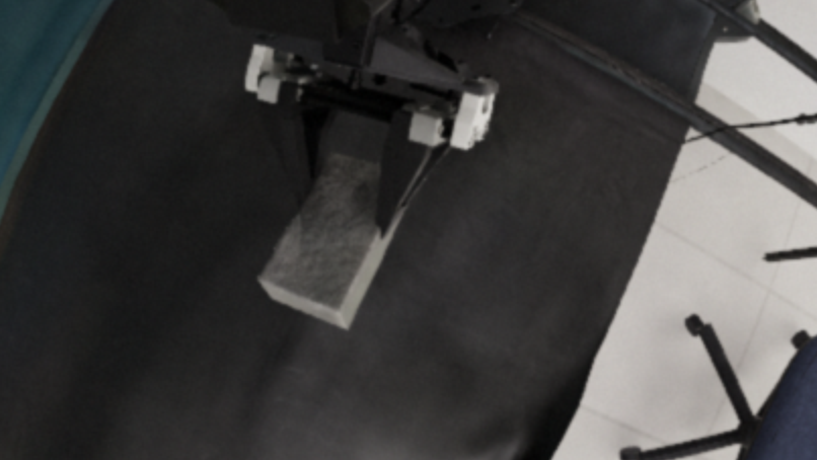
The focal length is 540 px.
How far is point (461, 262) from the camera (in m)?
0.53
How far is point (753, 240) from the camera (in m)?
1.35
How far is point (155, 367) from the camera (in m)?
0.49
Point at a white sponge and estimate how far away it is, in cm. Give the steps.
Pixel: (329, 238)
Opposite edges: (300, 309), (372, 162)
Span in the image = sqrt((372 - 300)**2 + (309 - 162)**2) = 164 px
Physical span ~ 10.6 cm
Distance from the camera = focal length * physical span / span in the image = 540 * 10.6 / 164 = 34.9 cm
